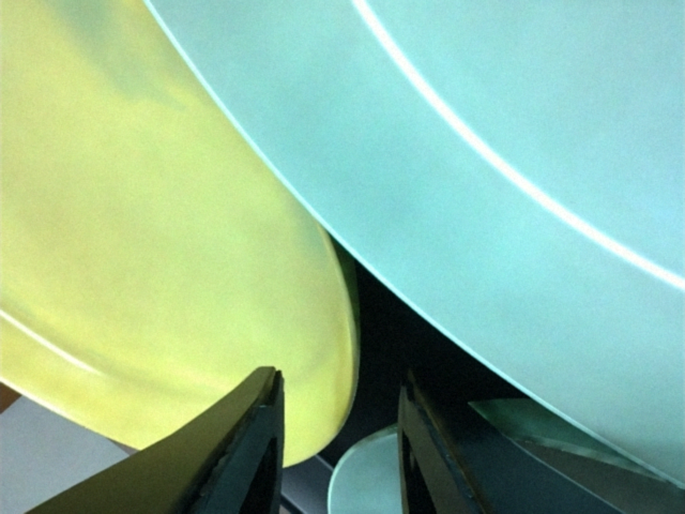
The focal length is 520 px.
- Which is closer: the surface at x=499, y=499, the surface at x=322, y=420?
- The surface at x=499, y=499
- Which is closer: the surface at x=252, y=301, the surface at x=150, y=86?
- The surface at x=150, y=86
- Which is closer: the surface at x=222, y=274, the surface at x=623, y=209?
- The surface at x=623, y=209
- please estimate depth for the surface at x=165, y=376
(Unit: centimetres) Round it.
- About 18 centimeters
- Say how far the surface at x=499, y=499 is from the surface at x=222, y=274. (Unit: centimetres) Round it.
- About 9 centimeters
